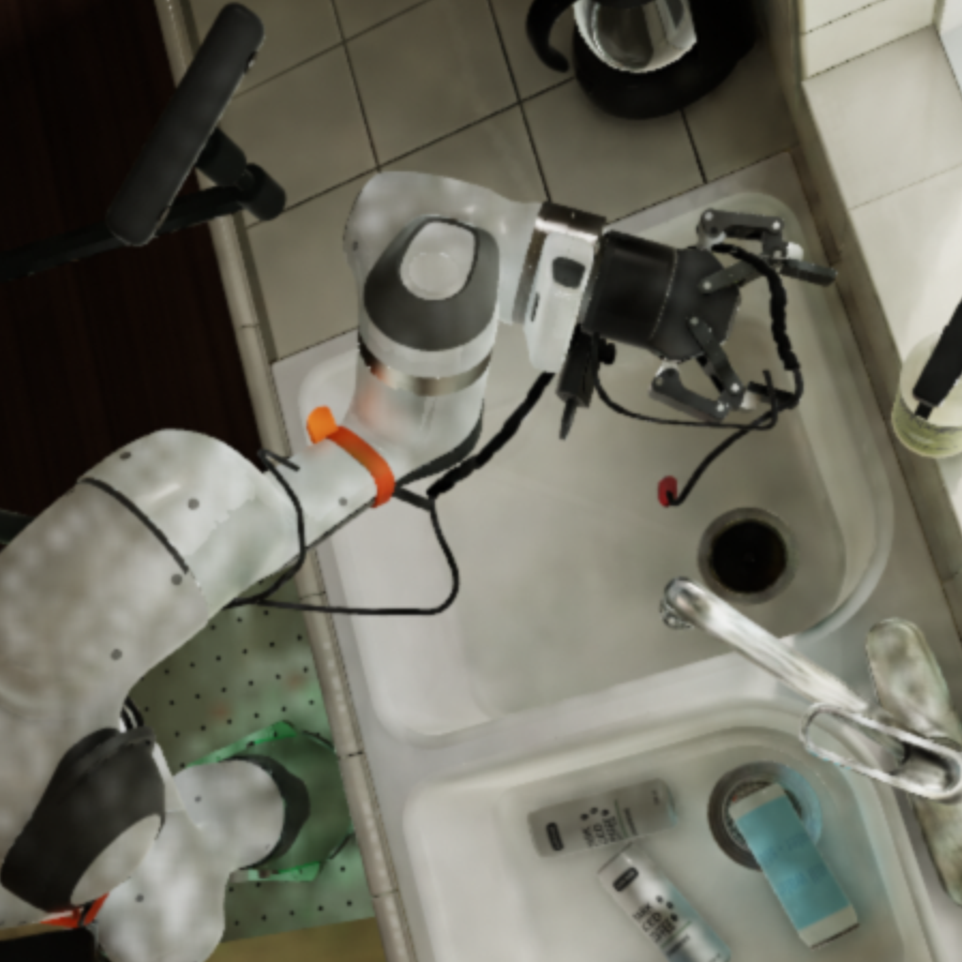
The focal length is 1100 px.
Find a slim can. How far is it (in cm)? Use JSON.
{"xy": [551, 821], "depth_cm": 118.0}
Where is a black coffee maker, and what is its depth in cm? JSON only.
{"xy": [718, 18], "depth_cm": 94.7}
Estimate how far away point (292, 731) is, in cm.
128.0
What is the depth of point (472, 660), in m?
1.337
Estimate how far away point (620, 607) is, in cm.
128.6
